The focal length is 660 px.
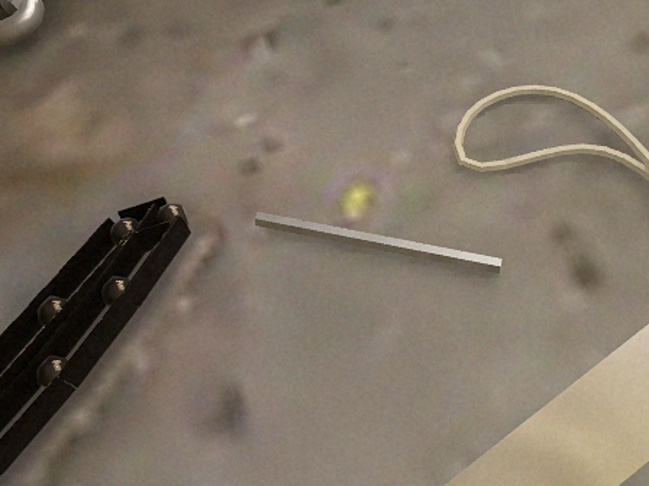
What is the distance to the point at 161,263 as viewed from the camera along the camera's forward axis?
0.126 m

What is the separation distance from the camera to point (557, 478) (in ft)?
0.345

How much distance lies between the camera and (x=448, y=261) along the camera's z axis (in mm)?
123

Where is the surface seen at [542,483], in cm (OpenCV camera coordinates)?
(3.4, 3.8, 10.5)

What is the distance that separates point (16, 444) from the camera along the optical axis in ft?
0.368

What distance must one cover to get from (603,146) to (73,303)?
4.18 inches

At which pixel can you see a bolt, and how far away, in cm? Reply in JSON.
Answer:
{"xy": [18, 6], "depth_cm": 16.1}

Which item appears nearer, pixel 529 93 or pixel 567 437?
pixel 567 437

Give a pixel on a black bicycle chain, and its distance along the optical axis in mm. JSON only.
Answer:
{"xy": [19, 381], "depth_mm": 114}

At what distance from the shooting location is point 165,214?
12.8 centimetres

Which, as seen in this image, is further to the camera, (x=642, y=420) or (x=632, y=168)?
(x=632, y=168)

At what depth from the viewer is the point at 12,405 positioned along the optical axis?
0.379ft

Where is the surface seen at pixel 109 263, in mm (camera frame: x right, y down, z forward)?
(-41, 4, 123)

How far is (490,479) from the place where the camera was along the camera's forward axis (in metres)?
0.106

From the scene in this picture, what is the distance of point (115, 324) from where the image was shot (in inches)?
4.75

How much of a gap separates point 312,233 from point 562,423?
0.182ft

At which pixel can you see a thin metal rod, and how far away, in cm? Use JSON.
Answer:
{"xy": [391, 245], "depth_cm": 12.5}

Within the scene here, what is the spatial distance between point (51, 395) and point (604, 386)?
0.094 m
